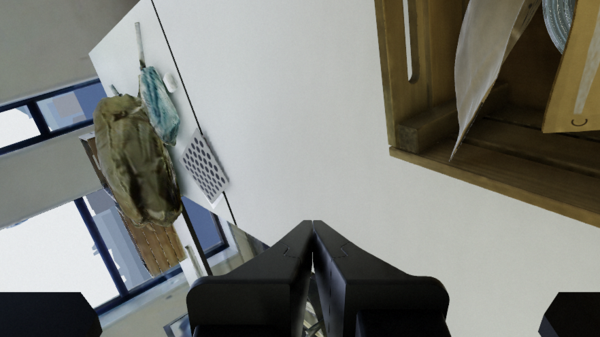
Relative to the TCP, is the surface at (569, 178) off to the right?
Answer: yep
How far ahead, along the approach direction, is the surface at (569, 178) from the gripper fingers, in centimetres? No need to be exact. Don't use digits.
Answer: ten centimetres
